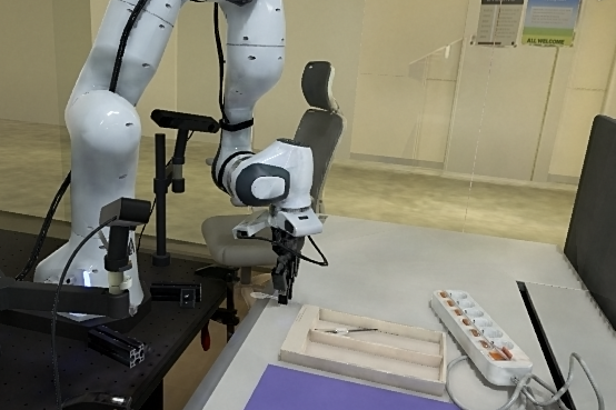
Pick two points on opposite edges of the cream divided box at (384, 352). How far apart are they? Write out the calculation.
True size ≈ 28.6 cm
Edges: (287, 333), (446, 365)
Size in the image = sqrt((446 - 287)^2 + (365 - 333)^2) = 162 px
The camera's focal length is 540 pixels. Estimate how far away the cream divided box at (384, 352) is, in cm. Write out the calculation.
Depth = focal length * true size / size in the image = 540 * 28.6 / 162 = 95.3 cm
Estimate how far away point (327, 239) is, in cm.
156.9
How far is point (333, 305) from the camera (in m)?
1.182
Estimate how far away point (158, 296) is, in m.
1.088
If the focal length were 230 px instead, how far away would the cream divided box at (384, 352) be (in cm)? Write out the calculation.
Depth = focal length * true size / size in the image = 230 * 28.6 / 162 = 40.6 cm
